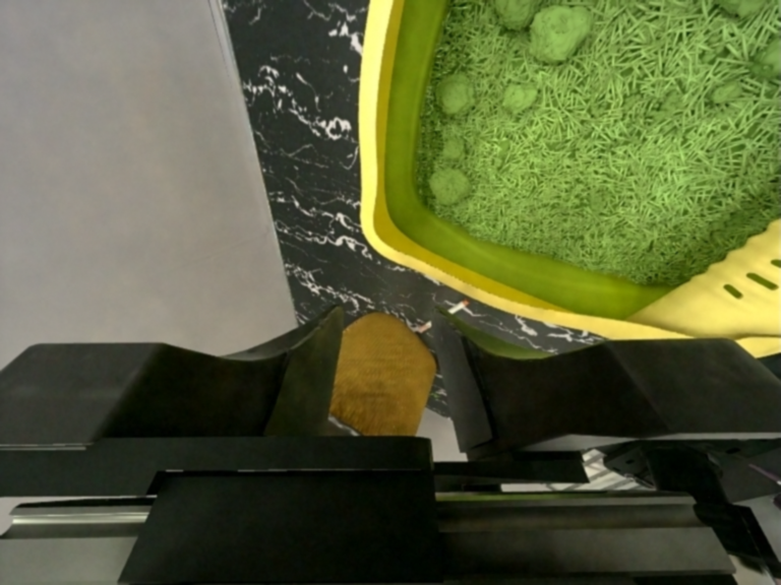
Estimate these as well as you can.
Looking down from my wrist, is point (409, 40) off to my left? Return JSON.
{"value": false}
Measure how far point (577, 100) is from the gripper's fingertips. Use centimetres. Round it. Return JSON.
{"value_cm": 23}
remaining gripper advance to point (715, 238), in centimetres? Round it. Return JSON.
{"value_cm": 8}
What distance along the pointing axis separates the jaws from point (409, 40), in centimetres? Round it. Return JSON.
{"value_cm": 20}
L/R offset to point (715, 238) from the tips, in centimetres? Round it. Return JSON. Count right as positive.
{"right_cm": 29}
